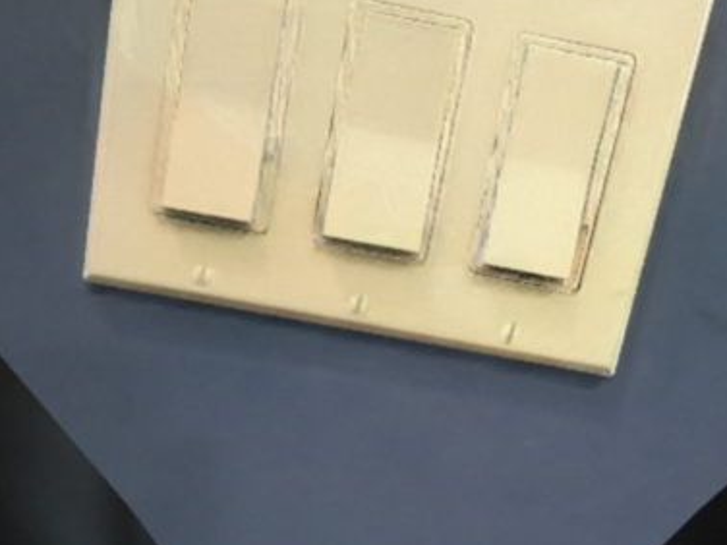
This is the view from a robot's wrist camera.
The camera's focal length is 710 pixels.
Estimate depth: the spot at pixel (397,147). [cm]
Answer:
about 20.1 cm
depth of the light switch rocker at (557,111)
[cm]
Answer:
about 20.0 cm
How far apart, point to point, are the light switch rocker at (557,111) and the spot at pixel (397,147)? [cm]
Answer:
about 4.5 cm
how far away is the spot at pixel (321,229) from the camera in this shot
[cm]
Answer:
about 20.5 cm
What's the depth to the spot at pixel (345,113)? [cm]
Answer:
about 20.0 cm
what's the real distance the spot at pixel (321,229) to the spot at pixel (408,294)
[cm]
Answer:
about 3.2 cm
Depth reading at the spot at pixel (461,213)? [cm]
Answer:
about 20.5 cm
